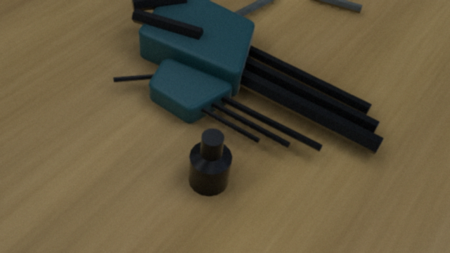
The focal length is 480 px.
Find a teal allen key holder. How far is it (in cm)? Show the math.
Pixel: (174, 36)
Edges: (138, 32), (378, 149)
Apparent size = √((378 − 138)² + (149 − 32)²) = 267 px
Physical size ≈ 14.3 cm
Depth = focal length × physical size / apparent size = 480 × 14.3 / 267 = 25.7 cm
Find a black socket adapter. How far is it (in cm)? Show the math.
Pixel: (204, 169)
Edges: (189, 158), (231, 165)
Apparent size = √((231 − 189)² + (165 − 158)²) = 43 px
Physical size ≈ 1.9 cm
Depth = focal length × physical size / apparent size = 480 × 1.9 / 43 = 21.2 cm
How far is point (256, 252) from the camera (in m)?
0.209
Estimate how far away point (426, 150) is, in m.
0.256
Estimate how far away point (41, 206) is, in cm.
21.5
